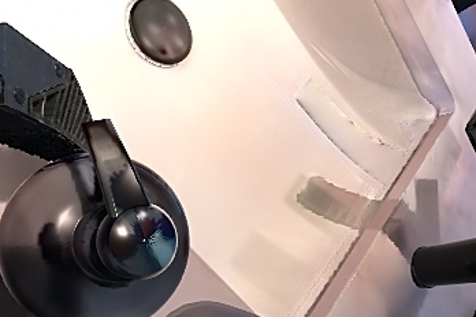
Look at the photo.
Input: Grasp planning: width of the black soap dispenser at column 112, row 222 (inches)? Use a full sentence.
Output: A gripper closing on the black soap dispenser at column 112, row 222 needs an opening of about 2.6 in.
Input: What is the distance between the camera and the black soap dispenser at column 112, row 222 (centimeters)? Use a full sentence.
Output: Looking through the camera, the black soap dispenser at column 112, row 222 is about 11.4 cm away.
